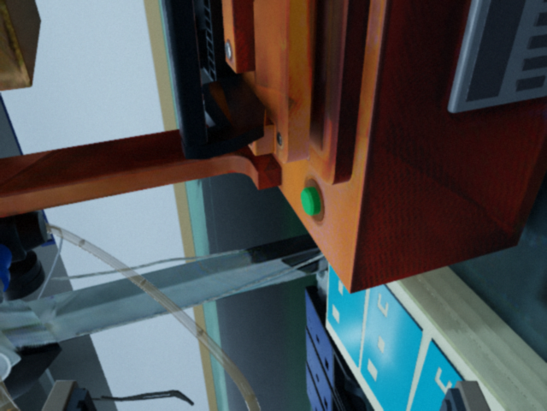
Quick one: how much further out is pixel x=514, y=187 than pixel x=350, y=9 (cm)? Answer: 7.6 cm
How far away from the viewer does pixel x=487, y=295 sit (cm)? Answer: 33.1 cm
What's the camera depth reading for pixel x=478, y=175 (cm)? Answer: 23.2 cm
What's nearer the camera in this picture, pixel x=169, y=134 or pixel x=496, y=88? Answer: Pixel x=496, y=88
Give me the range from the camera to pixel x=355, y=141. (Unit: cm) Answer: 20.7 cm
